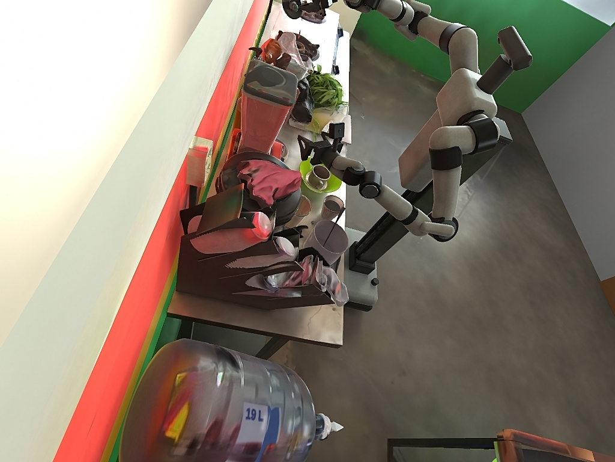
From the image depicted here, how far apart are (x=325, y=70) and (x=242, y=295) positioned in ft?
3.917

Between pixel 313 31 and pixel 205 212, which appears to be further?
pixel 313 31

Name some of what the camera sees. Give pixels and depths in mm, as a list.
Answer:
- black jug lid [284, 87]: 804 mm
- pink cloth [260, 176]: 781 mm

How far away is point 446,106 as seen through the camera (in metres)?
1.014

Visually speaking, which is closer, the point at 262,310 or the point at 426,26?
the point at 262,310

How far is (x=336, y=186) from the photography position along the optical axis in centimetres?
125.3

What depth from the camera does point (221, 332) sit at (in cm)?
145.8

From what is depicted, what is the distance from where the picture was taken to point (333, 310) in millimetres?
1015

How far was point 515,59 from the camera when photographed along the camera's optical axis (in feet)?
2.719

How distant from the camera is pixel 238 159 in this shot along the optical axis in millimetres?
839

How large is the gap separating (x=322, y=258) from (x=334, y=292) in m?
0.095

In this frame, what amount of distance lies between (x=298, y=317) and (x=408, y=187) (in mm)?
655

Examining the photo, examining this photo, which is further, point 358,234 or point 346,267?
point 358,234

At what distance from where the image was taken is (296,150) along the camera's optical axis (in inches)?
52.93

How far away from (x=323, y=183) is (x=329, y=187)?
47 mm

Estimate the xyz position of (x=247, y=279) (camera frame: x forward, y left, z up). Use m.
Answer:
(0.796, 0.150, -0.120)

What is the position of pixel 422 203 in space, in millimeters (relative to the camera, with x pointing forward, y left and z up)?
(1353, -485, 118)

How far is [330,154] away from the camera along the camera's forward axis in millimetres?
943
